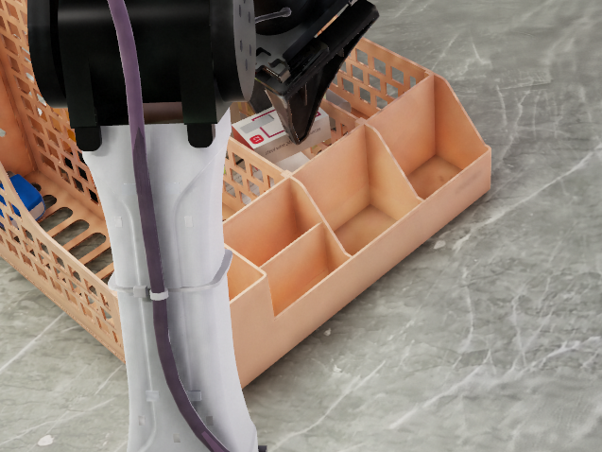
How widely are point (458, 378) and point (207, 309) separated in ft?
1.096

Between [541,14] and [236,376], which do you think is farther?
[541,14]

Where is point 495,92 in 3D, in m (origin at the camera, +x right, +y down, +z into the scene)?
(0.177, -0.122, 1.057)

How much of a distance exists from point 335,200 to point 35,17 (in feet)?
1.485

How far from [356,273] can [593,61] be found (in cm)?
35.6

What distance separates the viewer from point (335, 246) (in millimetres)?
873

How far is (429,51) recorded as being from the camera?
111.0 centimetres

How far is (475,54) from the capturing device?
3.610 ft

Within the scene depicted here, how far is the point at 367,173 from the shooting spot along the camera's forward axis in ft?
3.075

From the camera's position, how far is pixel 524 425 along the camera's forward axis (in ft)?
2.607

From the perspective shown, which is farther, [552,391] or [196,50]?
[552,391]

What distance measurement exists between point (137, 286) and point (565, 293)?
17.25 inches

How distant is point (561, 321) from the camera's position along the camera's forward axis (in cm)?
85.7

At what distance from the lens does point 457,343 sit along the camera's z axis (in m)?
0.852

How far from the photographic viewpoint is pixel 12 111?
986 millimetres

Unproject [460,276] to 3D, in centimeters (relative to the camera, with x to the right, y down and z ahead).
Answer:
(12.4, 3.9, 89.9)

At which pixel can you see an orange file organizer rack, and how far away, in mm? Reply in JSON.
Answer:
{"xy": [414, 182], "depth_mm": 974}

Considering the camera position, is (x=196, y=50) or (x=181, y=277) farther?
(x=181, y=277)
